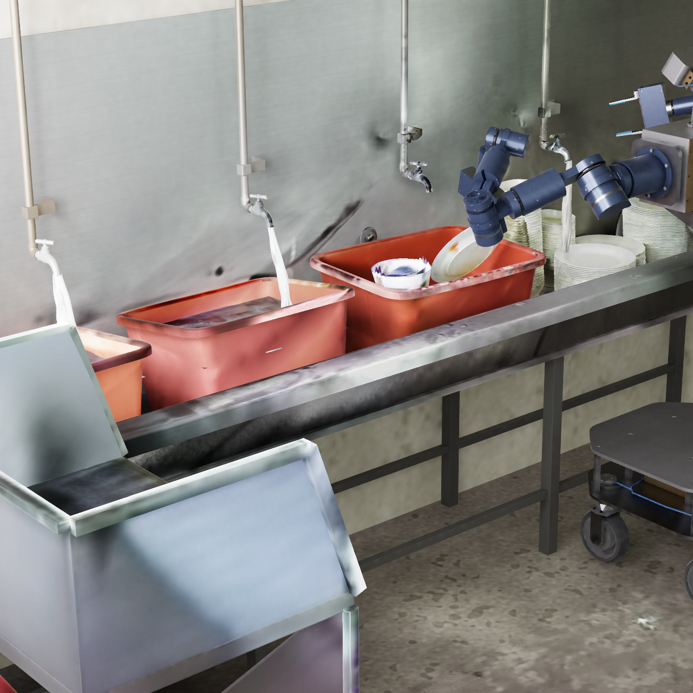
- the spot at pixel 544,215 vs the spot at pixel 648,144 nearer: the spot at pixel 648,144
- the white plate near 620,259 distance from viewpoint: 5.17 m
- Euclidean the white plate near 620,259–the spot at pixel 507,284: 0.63 m
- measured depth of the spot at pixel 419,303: 4.51 m
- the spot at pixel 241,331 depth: 4.16 m
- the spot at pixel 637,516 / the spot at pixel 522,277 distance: 0.75 m
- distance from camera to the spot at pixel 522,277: 4.73 m
